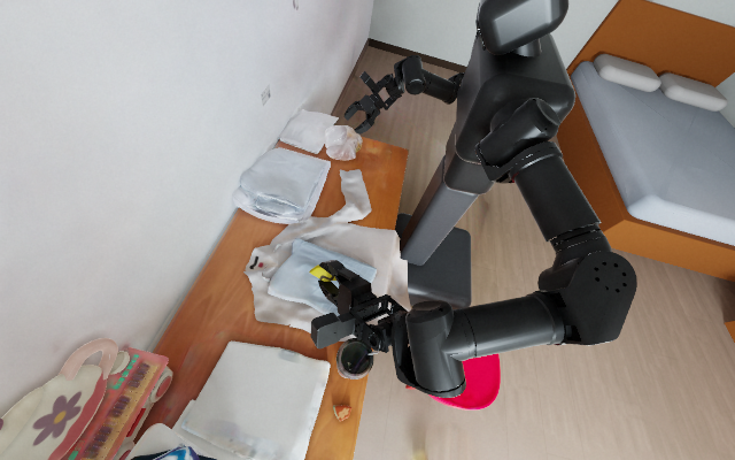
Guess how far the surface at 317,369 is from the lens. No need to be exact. 30 in.
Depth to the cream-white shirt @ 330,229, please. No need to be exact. 40 in.
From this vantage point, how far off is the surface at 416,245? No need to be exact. 48 in.
